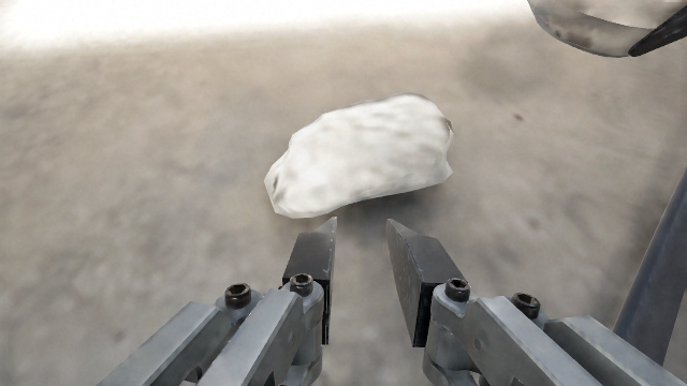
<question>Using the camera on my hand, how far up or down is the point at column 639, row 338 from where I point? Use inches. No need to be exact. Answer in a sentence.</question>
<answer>In the wrist camera image, the vertical offset of the point at column 639, row 338 from the gripper's pointing line is 3 in down.</answer>
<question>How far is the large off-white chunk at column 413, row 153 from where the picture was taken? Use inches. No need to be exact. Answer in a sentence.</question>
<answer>The camera sees the large off-white chunk at a depth of 8 in.</answer>
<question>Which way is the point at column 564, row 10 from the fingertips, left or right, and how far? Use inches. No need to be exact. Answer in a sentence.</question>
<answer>Relative to the jaws, the side-to-side position of the point at column 564, row 10 is 4 in to the right.</answer>
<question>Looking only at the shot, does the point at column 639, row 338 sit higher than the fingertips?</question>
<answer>No.</answer>
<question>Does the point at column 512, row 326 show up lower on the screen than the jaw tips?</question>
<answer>Yes.</answer>
